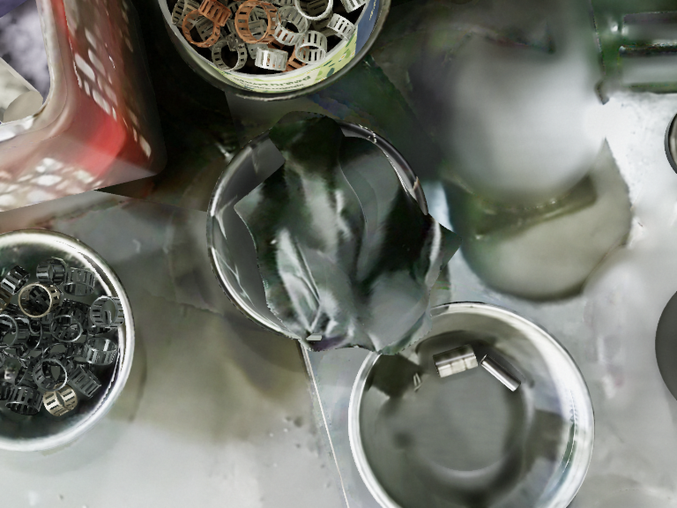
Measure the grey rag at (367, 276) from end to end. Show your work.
True span ≈ 20.3 cm
Endpoints: (274, 172), (422, 337)
Apparent span = √((422 - 274)² + (337 - 172)²) = 222 px
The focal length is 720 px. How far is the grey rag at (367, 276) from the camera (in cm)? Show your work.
Distance from the camera = focal length × true span / apparent span = 720 × 20.3 / 222 = 65.8 cm
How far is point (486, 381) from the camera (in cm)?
72.3
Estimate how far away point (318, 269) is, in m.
0.672
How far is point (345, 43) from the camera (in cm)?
65.0
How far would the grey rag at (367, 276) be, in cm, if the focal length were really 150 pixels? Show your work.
Distance from the camera = focal length × true span / apparent span = 150 × 20.3 / 222 = 13.7 cm
